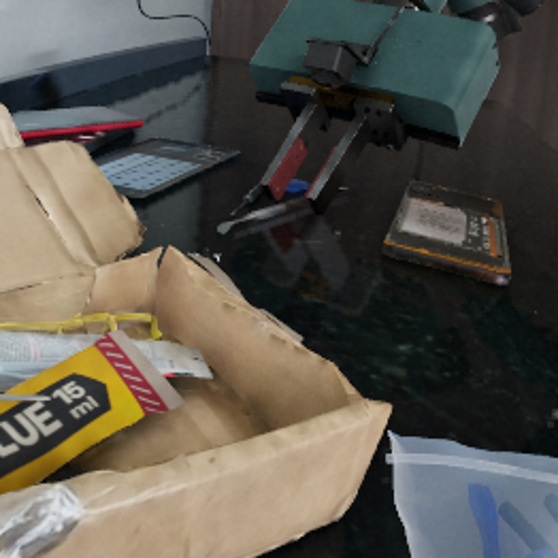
1. Depth check: which is nearer the camera, the red framed phone located at [71, 120] or the spot at pixel [550, 94]?
The red framed phone located at [71, 120]
2. Distance from the red framed phone located at [71, 120] to the phone back cover located at [141, 167]?
10.4 cm
3. camera distance: the spot at pixel [109, 299] less than the spot at pixel [529, 3]?
Yes
4. Need the farther of the spot at pixel [439, 265] and the phone back cover located at [141, 167] from the camera.
The phone back cover located at [141, 167]
